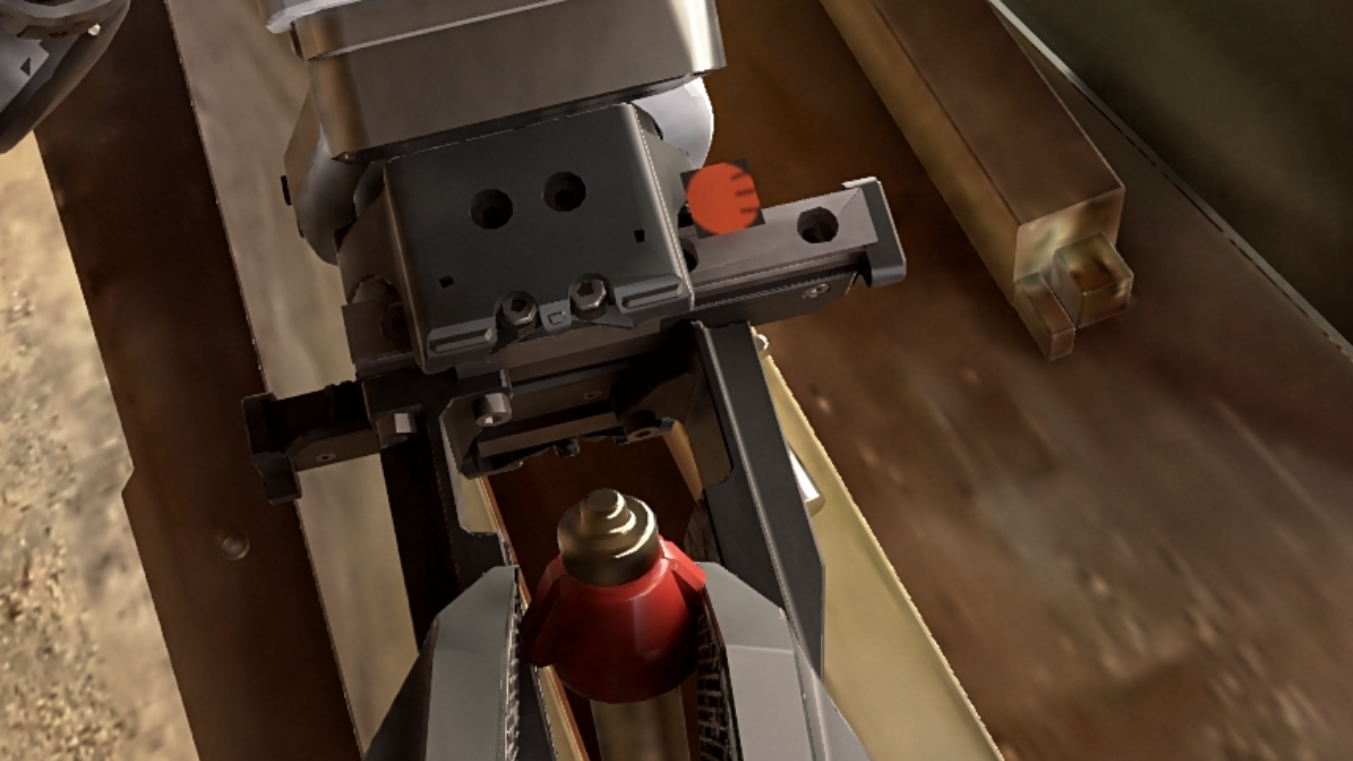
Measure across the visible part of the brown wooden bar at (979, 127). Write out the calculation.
Physical size ≈ 5.2 cm
Endpoints: (922, 164), (1049, 84)
Size in the image = sqrt((1049 - 922)^2 + (164 - 84)^2) = 150 px
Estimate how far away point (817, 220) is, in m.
0.20
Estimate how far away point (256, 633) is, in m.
0.45
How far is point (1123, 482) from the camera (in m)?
0.41
